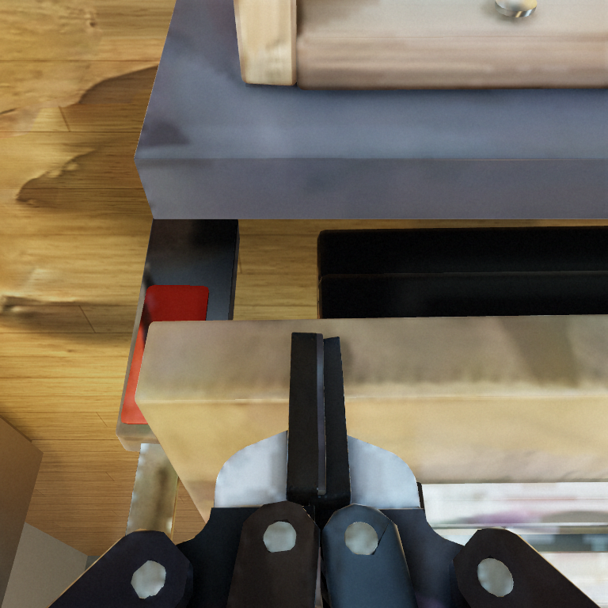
Prompt: what is distance between the surface at column 69, row 218 and the surface at column 104, row 188
(in inches)
Response: 5.2 inches

Prompt: what is distance between the surface at column 284, row 522 and the surface at column 103, row 168
(in inches)
Response: 42.3 inches

Prompt: what is distance between the surface at column 55, row 316 and the surface at column 479, row 10
(in inches)
Response: 59.7 inches

Prompt: Work out how far the surface at column 456, row 574 is from the camera's viewpoint. (in inches)
Response: 3.1 inches

